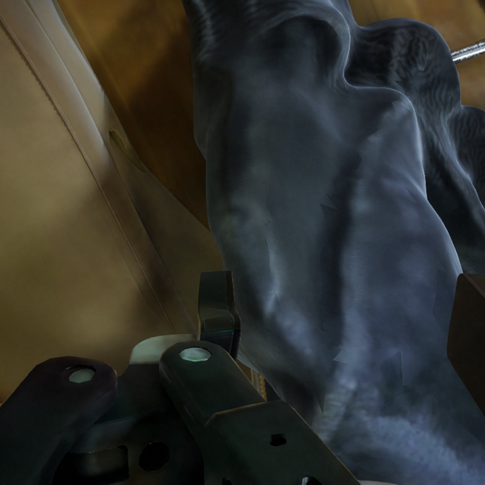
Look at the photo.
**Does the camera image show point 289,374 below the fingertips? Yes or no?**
yes

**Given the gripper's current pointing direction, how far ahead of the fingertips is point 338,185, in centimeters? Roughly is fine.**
31

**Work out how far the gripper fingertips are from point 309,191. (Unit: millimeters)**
289

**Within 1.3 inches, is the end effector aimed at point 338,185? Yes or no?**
no

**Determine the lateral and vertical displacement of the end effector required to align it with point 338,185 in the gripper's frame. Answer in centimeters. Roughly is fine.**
right: 6 and down: 5

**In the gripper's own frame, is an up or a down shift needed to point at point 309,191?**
down

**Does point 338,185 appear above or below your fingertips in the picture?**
above

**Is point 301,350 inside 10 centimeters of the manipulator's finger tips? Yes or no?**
no

